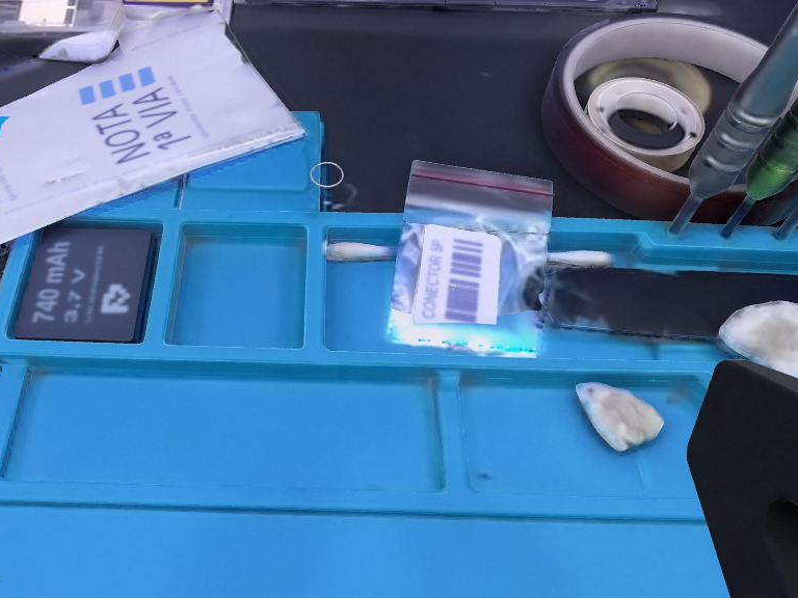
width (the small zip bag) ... 4 cm
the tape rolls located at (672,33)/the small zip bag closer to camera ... The small zip bag
